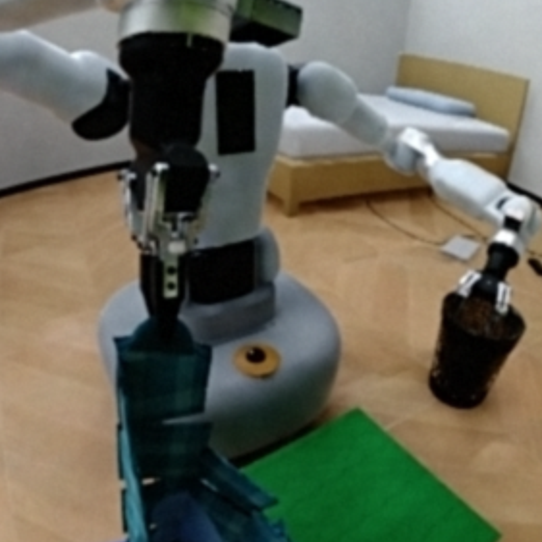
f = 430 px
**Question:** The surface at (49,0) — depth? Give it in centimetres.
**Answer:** 26.3 centimeters.

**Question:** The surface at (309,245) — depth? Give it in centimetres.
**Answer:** 193.1 centimeters.

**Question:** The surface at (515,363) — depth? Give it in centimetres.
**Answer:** 125.0 centimeters.

